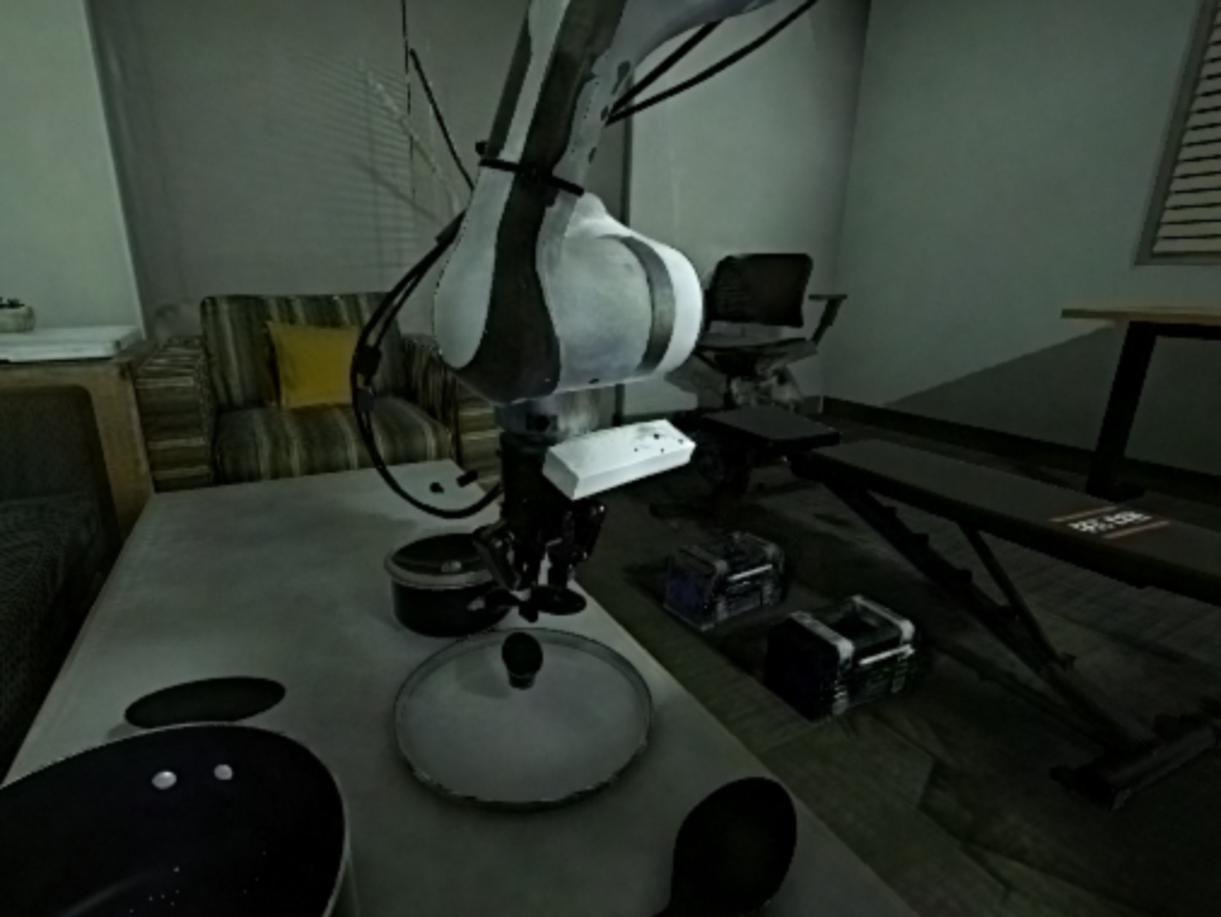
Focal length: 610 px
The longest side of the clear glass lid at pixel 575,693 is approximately 0.22 m.
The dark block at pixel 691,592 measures 0.19 m across.
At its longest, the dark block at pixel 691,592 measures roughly 0.32 m.
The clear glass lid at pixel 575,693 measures 0.16 m across.
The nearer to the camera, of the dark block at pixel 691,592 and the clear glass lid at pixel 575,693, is the clear glass lid.
